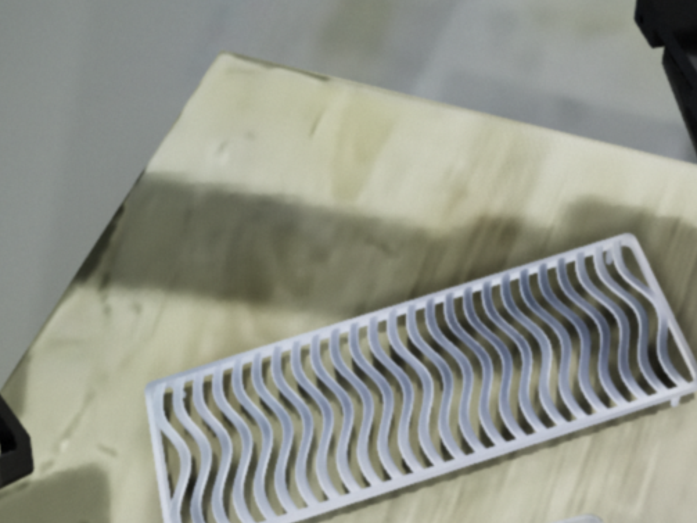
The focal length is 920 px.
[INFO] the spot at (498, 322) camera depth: 42cm
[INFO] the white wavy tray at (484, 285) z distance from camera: 43cm
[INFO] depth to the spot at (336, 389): 42cm
